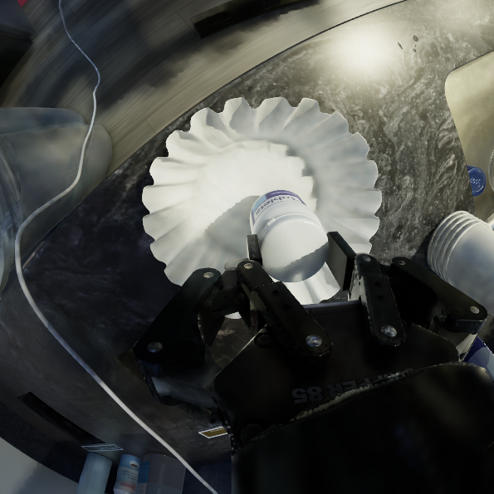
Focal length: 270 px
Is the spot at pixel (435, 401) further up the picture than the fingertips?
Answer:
No.
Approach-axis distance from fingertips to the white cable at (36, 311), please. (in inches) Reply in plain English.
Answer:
The white cable: 2.4 in.
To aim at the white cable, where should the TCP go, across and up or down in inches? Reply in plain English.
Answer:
You'd go 11.7 in left and 4.9 in down.
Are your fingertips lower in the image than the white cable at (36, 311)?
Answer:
No.
